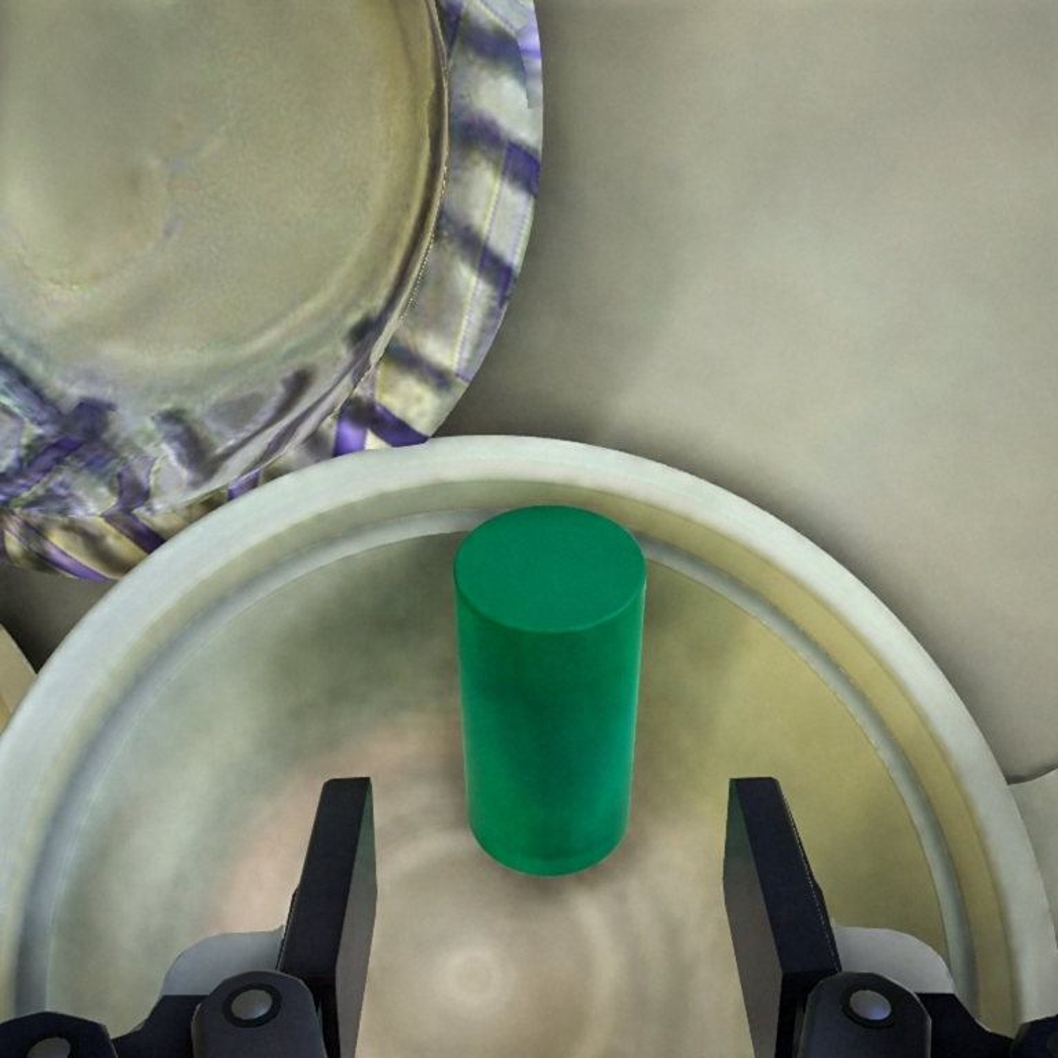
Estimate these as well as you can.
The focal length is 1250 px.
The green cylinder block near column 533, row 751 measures 1 inch across.
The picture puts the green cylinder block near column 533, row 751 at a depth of 8 inches.
